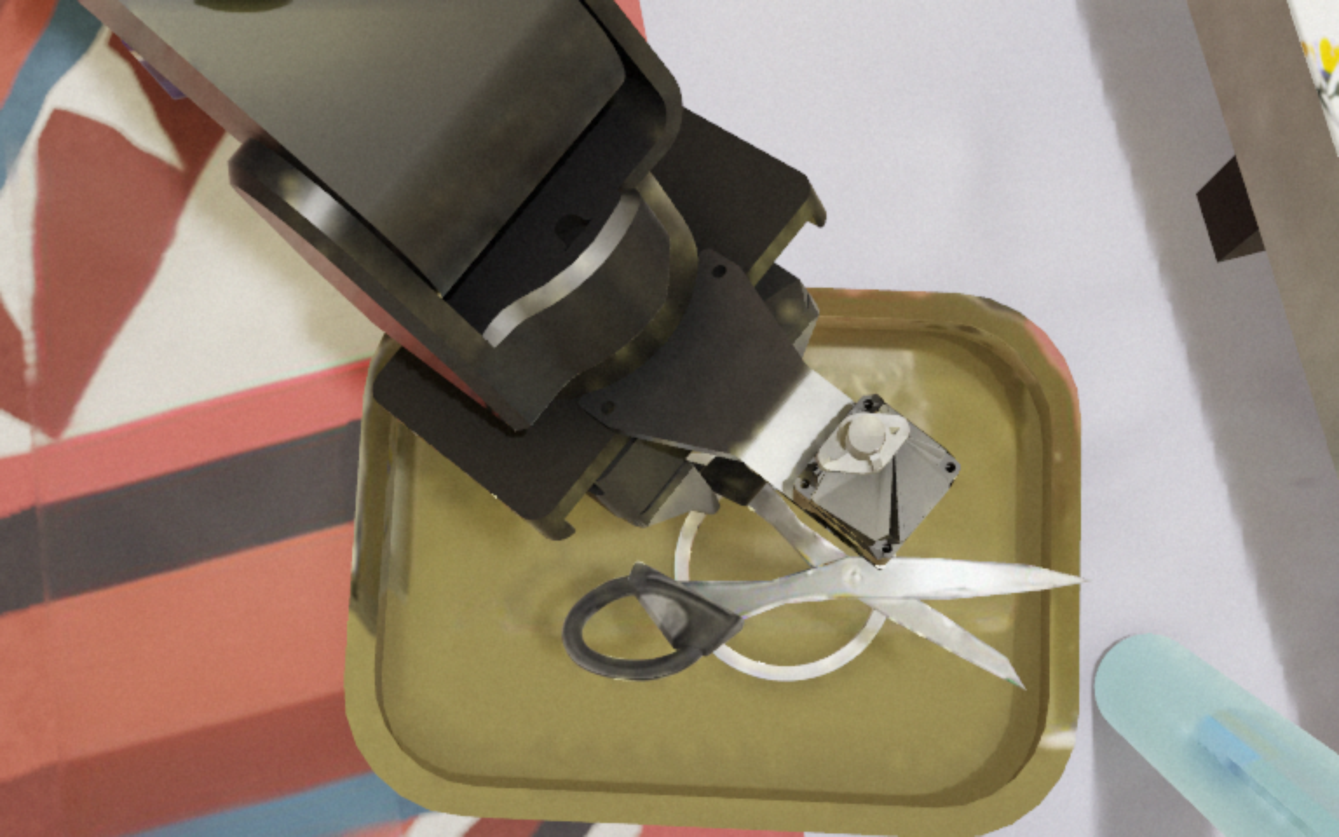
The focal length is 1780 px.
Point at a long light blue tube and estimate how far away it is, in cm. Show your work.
Position in the image: (1196, 729)
Edges: (1185, 797), (1255, 697)
Apparent size = √((1255 - 1185)² + (797 - 697)²) = 122 px
Real size ≈ 3.8 cm
Depth = focal length × real size / apparent size = 1780 × 3.8 / 122 = 55.4 cm
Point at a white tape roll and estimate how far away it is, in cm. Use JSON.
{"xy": [788, 675], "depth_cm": 64.3}
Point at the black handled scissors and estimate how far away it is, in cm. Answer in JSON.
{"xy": [890, 593], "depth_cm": 48.8}
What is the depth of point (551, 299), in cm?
36.0
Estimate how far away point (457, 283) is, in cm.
36.8
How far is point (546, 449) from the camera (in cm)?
40.3
